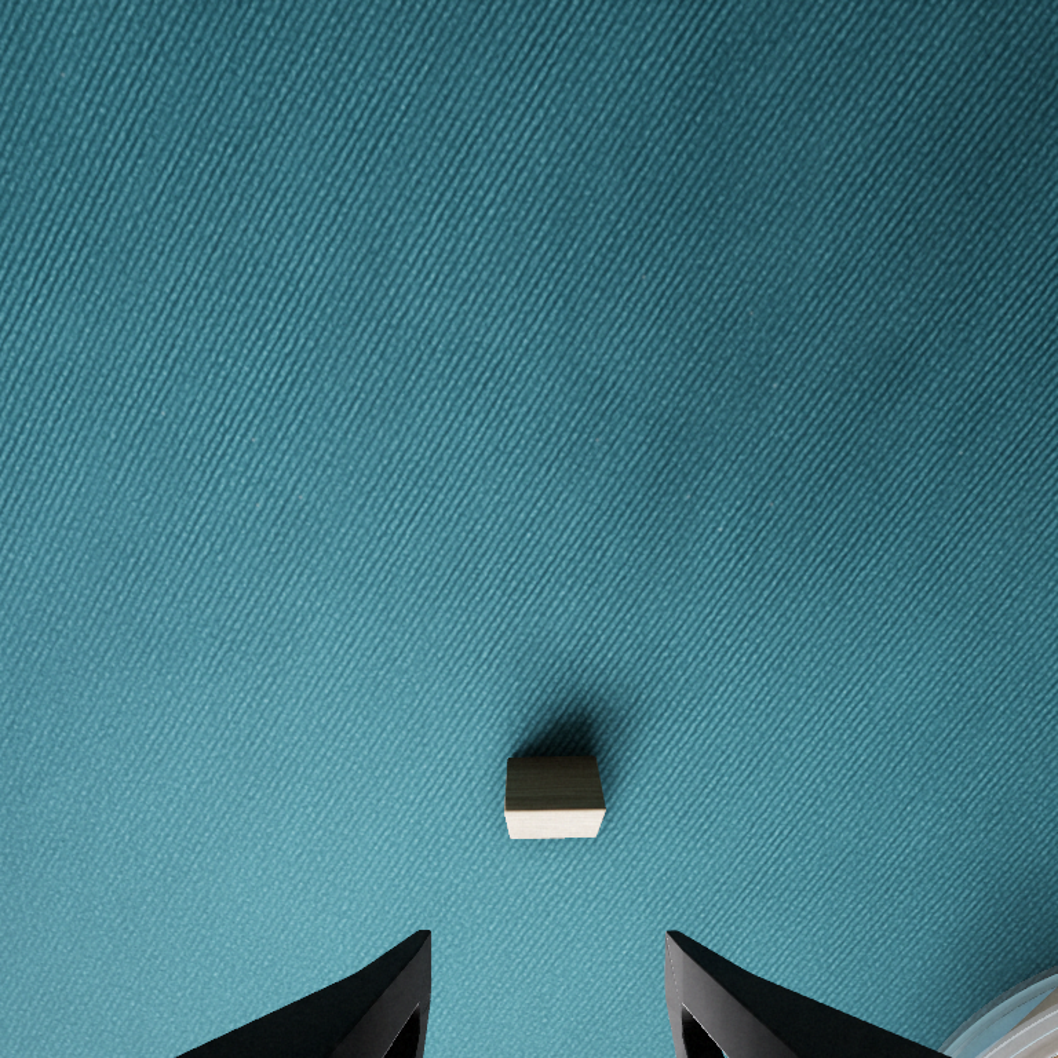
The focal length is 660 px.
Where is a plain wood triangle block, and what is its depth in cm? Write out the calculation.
Pixel: (531, 798)
Opposite edges: (504, 798), (603, 796)
Span in the image = √((603 - 504)² + (798 - 796)²) = 99 px
Physical span ≈ 2.7 cm
Distance from the camera = focal length × physical span / span in the image = 660 × 2.7 / 99 = 18.0 cm
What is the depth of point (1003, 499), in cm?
18.9
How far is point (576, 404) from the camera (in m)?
0.183
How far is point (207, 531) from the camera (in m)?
0.190
